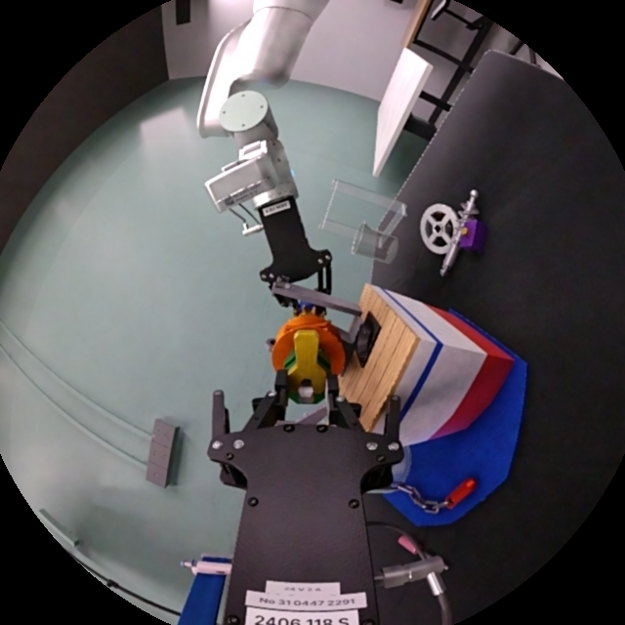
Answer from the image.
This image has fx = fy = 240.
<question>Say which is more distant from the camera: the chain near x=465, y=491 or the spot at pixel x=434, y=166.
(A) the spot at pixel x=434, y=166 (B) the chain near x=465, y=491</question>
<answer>A</answer>
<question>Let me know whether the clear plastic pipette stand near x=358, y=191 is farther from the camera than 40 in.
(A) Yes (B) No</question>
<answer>B</answer>
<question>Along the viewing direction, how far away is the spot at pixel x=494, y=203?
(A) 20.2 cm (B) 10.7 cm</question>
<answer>A</answer>
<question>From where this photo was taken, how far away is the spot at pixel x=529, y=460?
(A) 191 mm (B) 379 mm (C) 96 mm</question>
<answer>C</answer>
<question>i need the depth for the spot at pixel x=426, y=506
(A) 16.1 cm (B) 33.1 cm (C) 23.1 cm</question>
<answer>A</answer>
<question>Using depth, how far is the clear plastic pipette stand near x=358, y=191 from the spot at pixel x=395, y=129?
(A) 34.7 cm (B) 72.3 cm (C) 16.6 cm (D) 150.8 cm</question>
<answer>B</answer>
